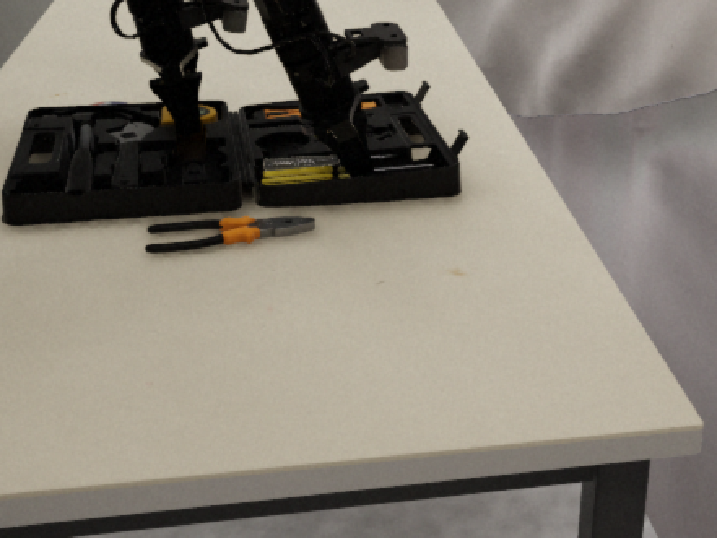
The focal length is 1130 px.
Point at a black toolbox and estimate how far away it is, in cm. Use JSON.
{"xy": [166, 182], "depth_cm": 114.2}
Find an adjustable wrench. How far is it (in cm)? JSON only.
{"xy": [129, 135], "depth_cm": 123.0}
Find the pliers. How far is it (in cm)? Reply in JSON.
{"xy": [291, 226], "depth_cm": 105.6}
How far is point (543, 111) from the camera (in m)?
2.146
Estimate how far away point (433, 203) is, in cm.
115.0
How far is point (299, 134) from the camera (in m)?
1.265
